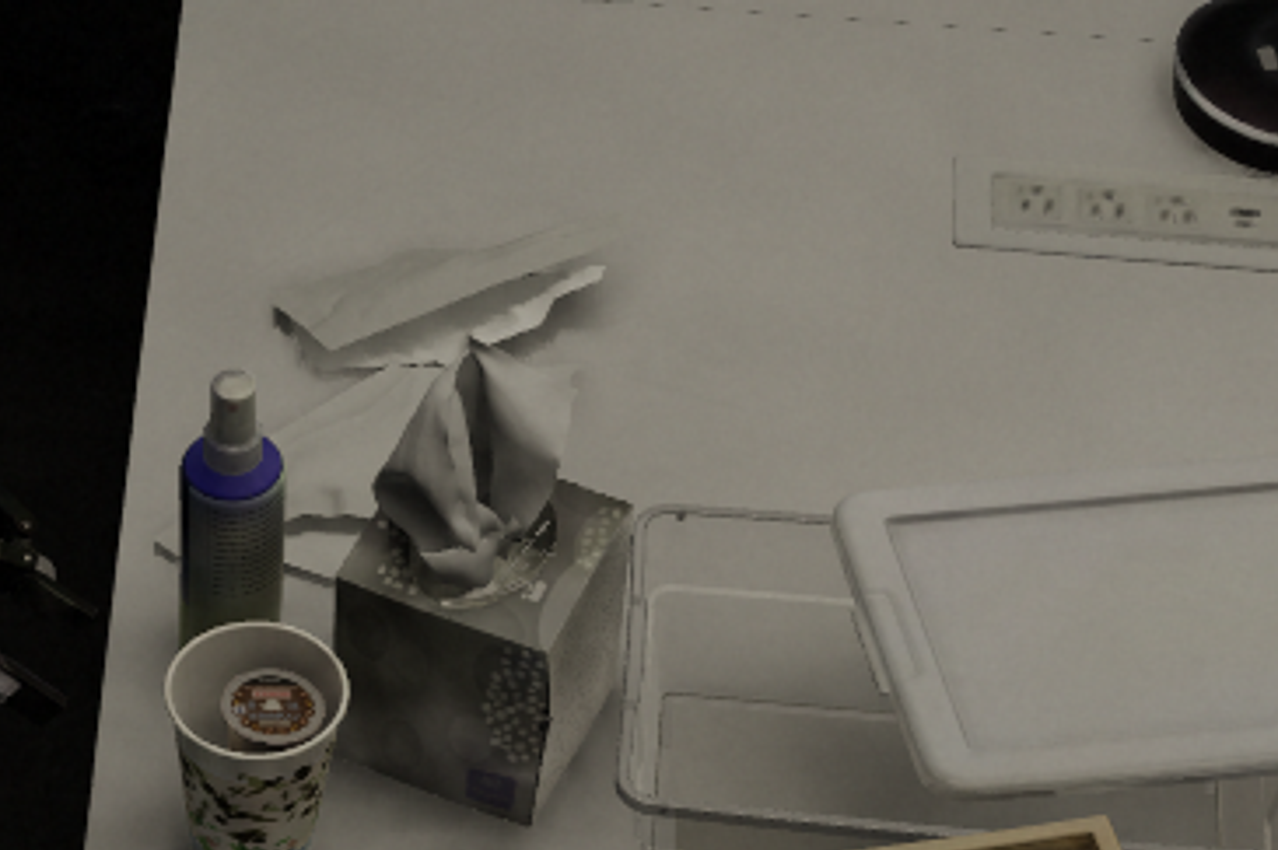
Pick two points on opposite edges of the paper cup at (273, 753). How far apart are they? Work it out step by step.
Physical span ~ 7.3 cm
Edges: (178, 753), (331, 753)
Span in pixels = 331 - 178 = 153 px
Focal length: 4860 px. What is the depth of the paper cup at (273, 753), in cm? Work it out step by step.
Depth = focal length * physical span / span in pixels = 4860 * 7.3 / 153 = 231.9 cm
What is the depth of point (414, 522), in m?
2.36
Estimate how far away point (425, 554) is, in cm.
233.8
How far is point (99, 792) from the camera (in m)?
2.43
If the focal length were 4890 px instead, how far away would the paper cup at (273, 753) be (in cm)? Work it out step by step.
Depth = focal length * physical span / span in pixels = 4890 * 7.3 / 153 = 233.3 cm
